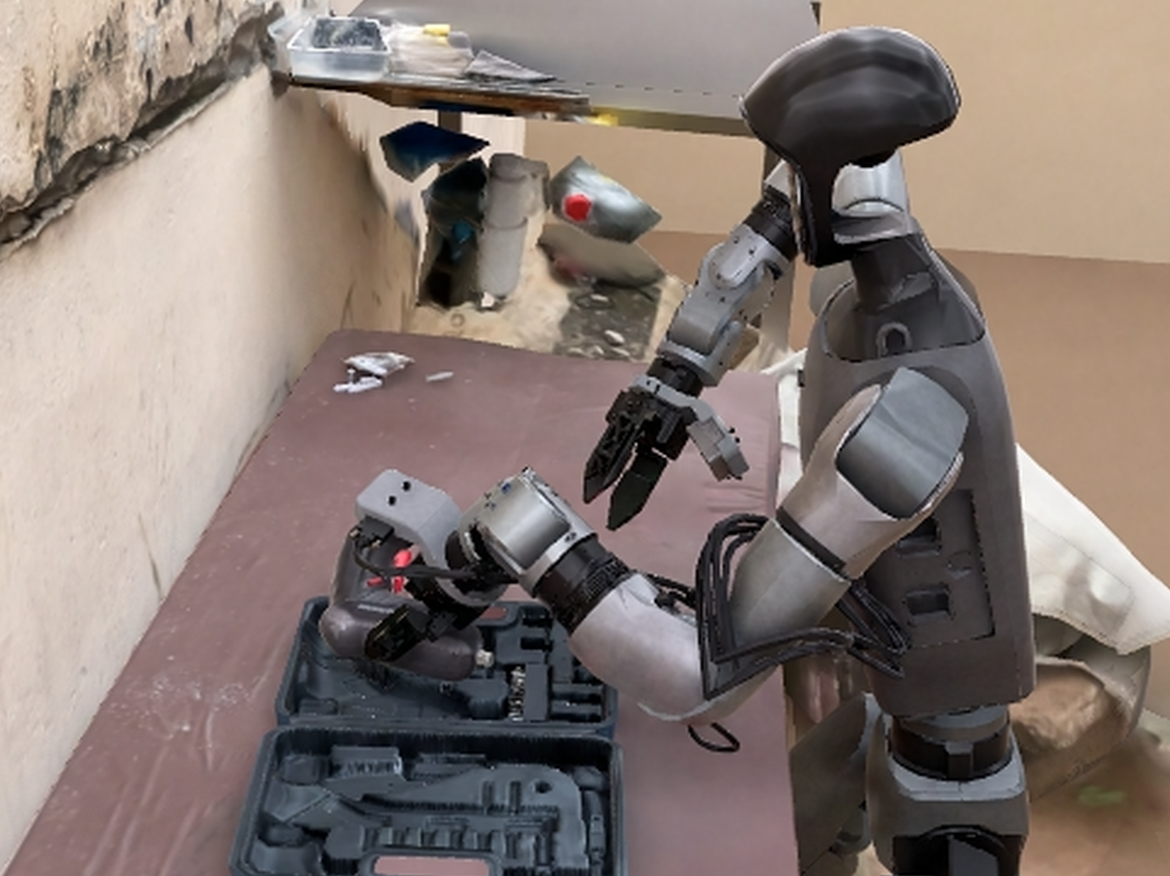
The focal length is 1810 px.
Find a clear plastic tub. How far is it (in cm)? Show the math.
Pixel: (317, 54)
Edge pixels: (287, 51), (391, 51)
Size in the image = 391 − 287 = 104 px
True size ≈ 11.4 cm
Distance from the camera = focal length × true size / size in the image = 1810 × 11.4 / 104 = 198.4 cm
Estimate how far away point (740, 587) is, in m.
1.124
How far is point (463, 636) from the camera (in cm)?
132.6
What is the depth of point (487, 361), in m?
2.029
